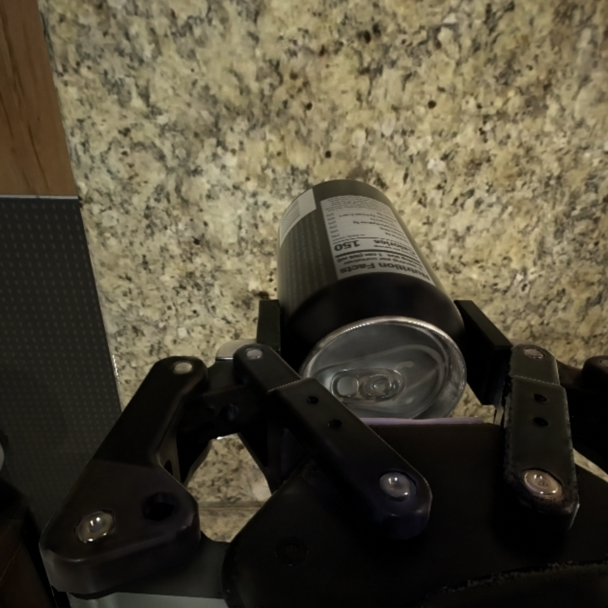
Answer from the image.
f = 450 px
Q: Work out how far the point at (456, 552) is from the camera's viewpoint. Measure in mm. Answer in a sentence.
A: The point at (456, 552) lies at roughly 72 millimetres from the camera.
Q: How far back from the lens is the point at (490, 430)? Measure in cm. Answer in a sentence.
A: From the viewpoint of this photo, the point at (490, 430) is 10.0 centimetres away.
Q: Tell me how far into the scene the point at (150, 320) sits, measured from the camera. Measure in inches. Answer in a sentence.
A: From where the picture was taken, the point at (150, 320) is about 14.5 inches away.
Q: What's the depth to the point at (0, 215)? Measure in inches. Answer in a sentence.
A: Relative to the camera, the point at (0, 215) sits at a depth of 46.3 inches.
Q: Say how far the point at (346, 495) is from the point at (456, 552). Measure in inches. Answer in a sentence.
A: The Euclidean distance from the point at (346, 495) to the point at (456, 552) measures 0.8 inches.
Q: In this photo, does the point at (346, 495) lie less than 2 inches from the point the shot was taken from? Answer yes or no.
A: no
